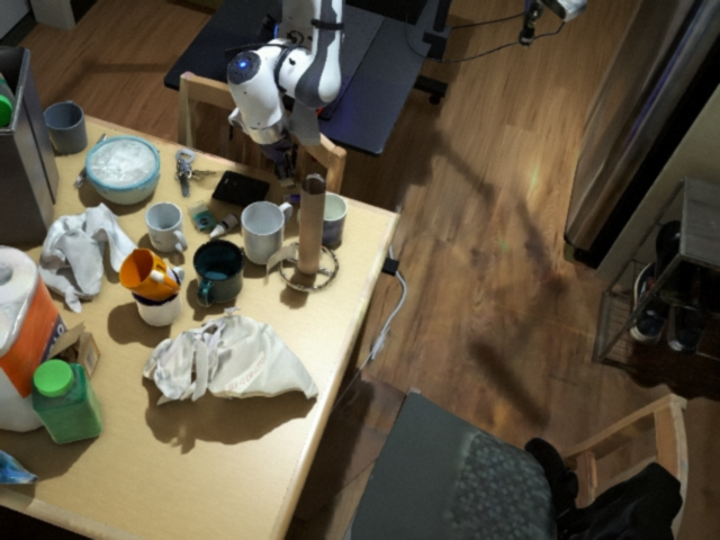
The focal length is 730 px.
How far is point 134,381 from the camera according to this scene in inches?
56.33

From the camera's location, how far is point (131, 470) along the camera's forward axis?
1335 mm

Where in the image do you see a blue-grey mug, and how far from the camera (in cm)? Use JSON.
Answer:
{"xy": [66, 117], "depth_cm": 173.4}

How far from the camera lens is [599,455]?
65.91 inches

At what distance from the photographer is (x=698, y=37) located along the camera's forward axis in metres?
1.840

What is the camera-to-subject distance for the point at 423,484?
5.511ft

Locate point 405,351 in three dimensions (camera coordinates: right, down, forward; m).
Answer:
(0.150, 0.268, 2.414)

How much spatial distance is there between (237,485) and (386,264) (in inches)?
52.51

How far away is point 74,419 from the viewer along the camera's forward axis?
4.197 ft

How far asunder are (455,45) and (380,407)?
1.811 metres

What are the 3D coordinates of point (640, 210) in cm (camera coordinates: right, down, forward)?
(89.6, -18.8, 234.4)

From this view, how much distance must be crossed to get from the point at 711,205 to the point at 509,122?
1.164m

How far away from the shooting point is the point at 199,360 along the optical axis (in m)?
1.314

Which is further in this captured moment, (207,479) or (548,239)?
(548,239)

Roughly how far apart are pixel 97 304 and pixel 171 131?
1.474 m

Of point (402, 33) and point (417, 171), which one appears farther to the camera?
point (417, 171)

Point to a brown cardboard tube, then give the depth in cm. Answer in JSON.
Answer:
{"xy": [314, 206], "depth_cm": 140.0}

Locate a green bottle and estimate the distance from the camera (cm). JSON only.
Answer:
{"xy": [64, 410], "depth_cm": 124.2}

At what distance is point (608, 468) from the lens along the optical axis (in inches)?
89.05

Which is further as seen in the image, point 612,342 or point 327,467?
point 612,342

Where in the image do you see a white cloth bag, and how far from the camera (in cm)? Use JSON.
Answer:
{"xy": [231, 367], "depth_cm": 132.3}
